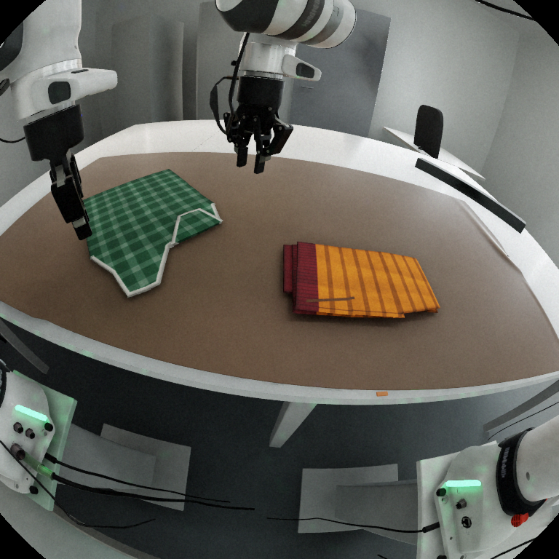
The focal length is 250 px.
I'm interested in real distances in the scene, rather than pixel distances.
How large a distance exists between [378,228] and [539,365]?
48.3 centimetres

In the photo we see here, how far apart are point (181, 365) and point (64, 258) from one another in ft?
1.20

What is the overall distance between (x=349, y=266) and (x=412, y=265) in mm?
137

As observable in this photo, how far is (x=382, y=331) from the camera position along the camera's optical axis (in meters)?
0.34

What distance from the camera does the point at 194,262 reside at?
400 mm

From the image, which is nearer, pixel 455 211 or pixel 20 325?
pixel 20 325

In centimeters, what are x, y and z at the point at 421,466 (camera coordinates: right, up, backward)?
(23.5, -31.1, -28.9)

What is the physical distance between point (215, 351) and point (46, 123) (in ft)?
1.08

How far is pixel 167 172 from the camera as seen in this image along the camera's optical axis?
2.180 ft

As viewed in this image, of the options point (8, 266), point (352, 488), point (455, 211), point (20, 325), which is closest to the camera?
point (20, 325)

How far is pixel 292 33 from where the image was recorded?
0.625 feet

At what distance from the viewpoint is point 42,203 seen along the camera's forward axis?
0.54 metres

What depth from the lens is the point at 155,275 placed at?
363 millimetres

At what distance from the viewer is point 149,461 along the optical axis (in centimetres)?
64.2

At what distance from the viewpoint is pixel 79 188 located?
222 millimetres

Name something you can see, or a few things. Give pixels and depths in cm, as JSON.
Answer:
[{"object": "shirt", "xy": [144, 239], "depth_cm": 42.5}, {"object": "trousers", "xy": [317, 284], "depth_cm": 36.5}]

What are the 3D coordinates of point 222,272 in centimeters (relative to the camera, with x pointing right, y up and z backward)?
(-9.0, 1.1, -38.9)

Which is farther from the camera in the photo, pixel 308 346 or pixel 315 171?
pixel 315 171
